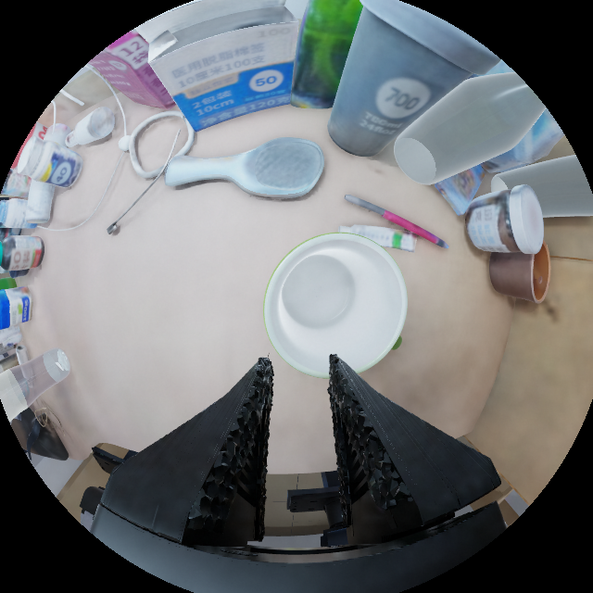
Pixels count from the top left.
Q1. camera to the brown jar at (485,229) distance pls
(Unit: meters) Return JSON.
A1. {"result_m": 0.189}

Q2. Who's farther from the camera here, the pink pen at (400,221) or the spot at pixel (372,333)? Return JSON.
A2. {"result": "pink pen at (400,221)"}

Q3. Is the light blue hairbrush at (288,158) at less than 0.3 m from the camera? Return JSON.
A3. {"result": true}

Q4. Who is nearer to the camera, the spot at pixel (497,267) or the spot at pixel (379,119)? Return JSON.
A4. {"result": "spot at pixel (379,119)"}

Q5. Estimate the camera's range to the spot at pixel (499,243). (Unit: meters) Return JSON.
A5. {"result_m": 0.178}

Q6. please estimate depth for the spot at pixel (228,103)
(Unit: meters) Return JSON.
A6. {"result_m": 0.155}

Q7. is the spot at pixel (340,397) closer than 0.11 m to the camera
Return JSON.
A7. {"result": true}

